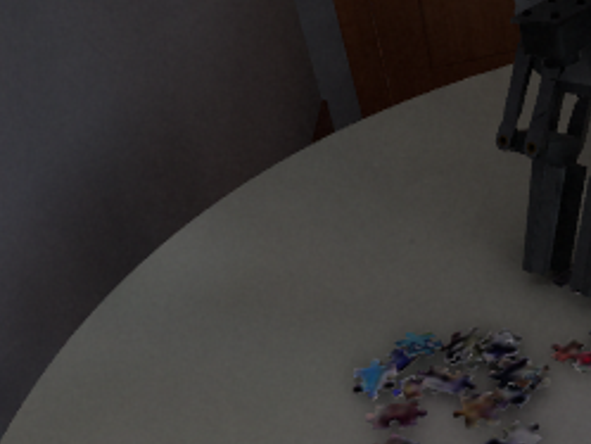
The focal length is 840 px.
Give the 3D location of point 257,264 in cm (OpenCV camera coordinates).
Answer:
(-2.4, 2.7, 53.1)

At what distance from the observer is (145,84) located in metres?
1.23

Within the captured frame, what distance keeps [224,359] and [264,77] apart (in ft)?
5.01

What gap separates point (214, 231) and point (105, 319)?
10.5cm

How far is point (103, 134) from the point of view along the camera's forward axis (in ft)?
3.50

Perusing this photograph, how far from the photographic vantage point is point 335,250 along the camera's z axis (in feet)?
1.71

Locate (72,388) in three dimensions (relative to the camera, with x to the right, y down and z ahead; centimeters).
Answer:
(-12.4, 9.2, 46.7)

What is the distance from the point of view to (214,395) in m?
0.43

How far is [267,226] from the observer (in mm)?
573

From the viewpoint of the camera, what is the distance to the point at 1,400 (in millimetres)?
768

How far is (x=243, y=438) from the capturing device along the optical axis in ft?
1.29

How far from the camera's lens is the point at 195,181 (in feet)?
4.48

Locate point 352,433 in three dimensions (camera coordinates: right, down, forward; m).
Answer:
(0.025, 0.095, 0.376)

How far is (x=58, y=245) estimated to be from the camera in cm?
91.3
